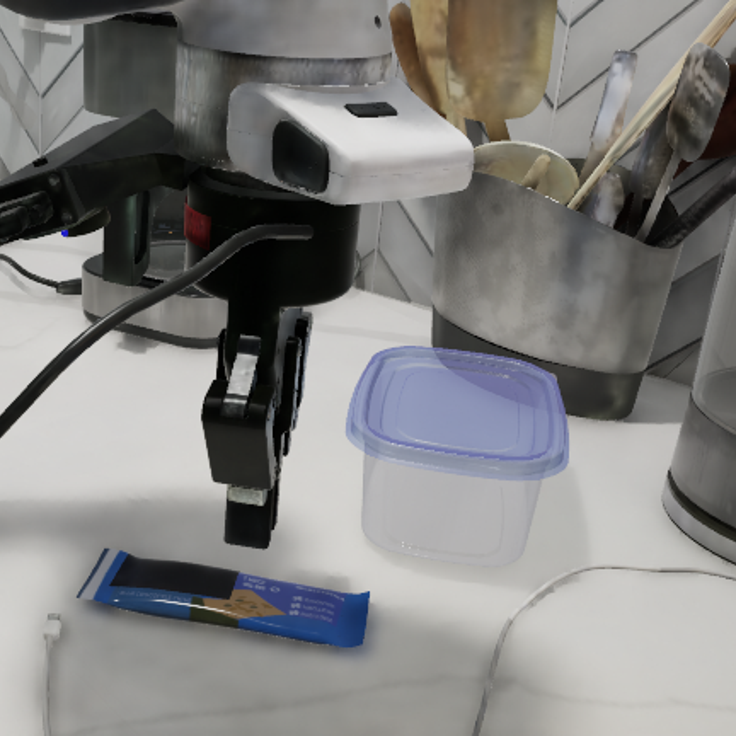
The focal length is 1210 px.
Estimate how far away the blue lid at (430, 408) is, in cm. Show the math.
Physical size ~ 12.3 cm
Endpoints: (351, 397), (569, 428)
Size in pixels = sqrt((569 - 351)**2 + (428 - 397)**2) = 220 px
Depth = focal length * physical size / size in pixels = 1210 * 12.3 / 220 = 67.7 cm
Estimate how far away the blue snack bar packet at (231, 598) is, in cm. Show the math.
Physical size ~ 14.3 cm
Endpoints: (90, 575), (365, 621)
Size in pixels = sqrt((365 - 90)**2 + (621 - 575)**2) = 279 px
Depth = focal length * physical size / size in pixels = 1210 * 14.3 / 279 = 62.0 cm
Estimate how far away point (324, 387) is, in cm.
89.2
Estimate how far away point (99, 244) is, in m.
1.191
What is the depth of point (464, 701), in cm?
55.9
